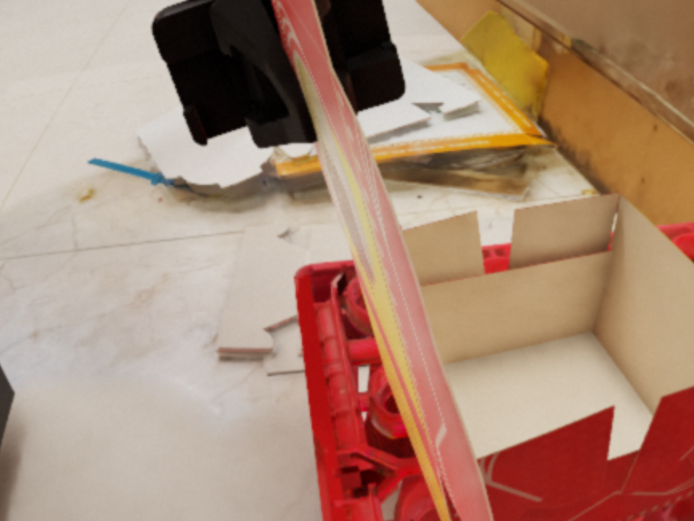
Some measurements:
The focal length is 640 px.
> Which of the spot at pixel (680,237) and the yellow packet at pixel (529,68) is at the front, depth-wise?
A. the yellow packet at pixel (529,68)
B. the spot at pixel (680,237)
B
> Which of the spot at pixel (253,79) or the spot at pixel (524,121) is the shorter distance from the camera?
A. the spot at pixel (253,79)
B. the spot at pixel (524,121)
A
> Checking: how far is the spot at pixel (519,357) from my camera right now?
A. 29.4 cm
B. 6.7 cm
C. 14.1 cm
A
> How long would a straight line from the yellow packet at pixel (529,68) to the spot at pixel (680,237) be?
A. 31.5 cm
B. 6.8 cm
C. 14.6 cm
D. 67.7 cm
D
